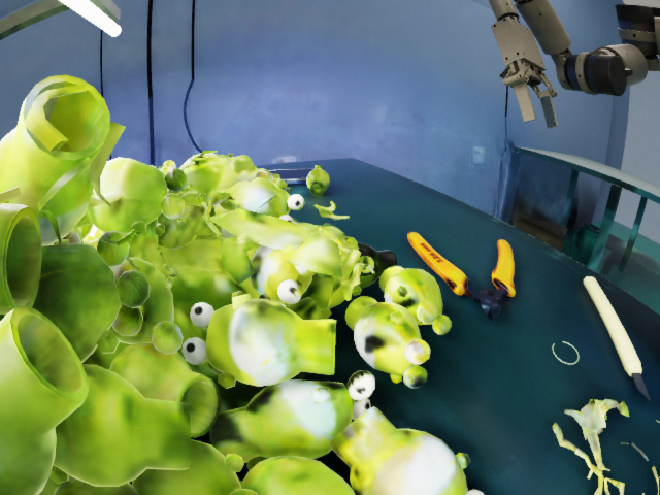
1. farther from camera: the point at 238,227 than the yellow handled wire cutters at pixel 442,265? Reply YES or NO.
NO.
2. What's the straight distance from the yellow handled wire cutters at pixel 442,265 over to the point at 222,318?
Approx. 16.8 cm.
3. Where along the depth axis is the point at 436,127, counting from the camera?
Approx. 128.3 cm.
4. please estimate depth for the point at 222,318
Approx. 9.6 cm.
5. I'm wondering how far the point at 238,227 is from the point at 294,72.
Approx. 107.3 cm.
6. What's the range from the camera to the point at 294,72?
Approx. 98.0 cm.
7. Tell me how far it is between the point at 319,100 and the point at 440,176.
Approx. 73.8 cm.
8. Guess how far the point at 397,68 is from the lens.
Approx. 109.6 cm.
